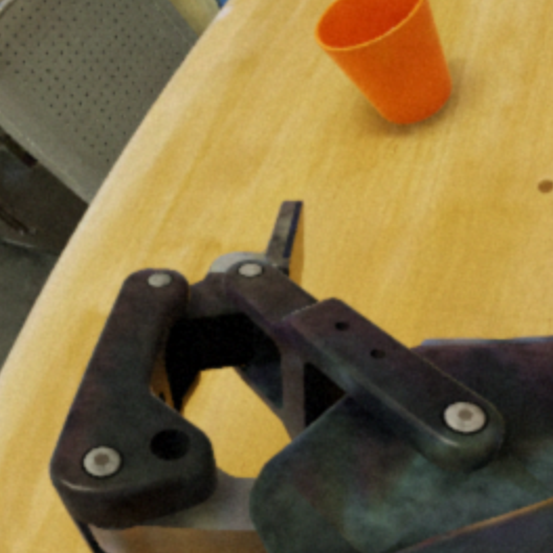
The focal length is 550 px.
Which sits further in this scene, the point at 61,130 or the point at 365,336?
the point at 61,130

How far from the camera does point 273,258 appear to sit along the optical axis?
0.125 meters

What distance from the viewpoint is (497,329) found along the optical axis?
0.843ft

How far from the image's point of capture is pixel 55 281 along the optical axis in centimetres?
52.2

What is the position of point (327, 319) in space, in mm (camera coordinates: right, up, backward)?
(9, -7, -94)

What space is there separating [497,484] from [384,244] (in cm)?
26.1

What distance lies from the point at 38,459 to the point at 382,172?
349mm

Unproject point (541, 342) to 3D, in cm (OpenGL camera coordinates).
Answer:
(4.8, -1.4, -9.4)

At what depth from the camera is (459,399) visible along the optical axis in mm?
76

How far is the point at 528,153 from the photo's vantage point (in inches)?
11.47

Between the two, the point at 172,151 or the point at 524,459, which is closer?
the point at 524,459

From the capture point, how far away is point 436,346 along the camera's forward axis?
0.317 ft

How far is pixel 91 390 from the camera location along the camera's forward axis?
0.085m

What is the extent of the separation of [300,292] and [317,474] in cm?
4.3

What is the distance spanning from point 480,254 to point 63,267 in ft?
1.328

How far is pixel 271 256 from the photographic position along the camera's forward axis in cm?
12.6

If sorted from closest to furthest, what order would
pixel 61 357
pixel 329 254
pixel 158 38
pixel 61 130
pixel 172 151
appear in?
pixel 329 254 < pixel 61 357 < pixel 172 151 < pixel 61 130 < pixel 158 38
